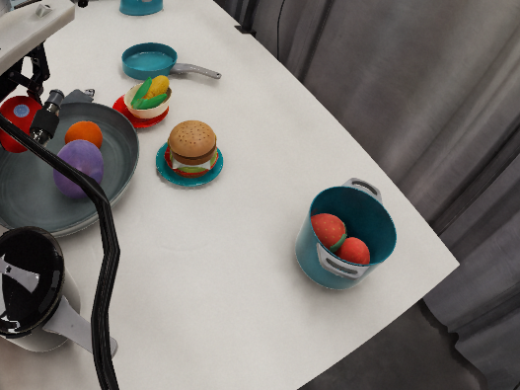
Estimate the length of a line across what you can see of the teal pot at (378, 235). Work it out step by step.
True size ≈ 13.2 cm
Opposite edges: (296, 257), (390, 215)
Size in the image = √((390 − 296)² + (257 − 215)²) = 103 px
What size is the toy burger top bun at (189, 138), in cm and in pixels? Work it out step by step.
True size ≈ 6.4 cm
Opposite edges: (168, 138), (215, 138)
Size in the image = 215 − 168 = 47 px
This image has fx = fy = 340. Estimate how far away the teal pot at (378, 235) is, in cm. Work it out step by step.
Depth = focal length × true size ÷ size in the image = 340 × 13.2 ÷ 103 = 43.6 cm
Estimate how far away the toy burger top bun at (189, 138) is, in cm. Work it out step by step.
Depth = focal length × true size ÷ size in the image = 340 × 6.4 ÷ 47 = 46.3 cm
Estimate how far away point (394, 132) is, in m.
1.208
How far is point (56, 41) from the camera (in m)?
0.589
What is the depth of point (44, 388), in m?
0.264
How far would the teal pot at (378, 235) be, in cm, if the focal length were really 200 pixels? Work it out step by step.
Depth = focal length × true size ÷ size in the image = 200 × 13.2 ÷ 103 = 25.6 cm
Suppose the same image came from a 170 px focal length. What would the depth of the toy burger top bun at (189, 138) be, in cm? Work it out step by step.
Depth = focal length × true size ÷ size in the image = 170 × 6.4 ÷ 47 = 23.1 cm
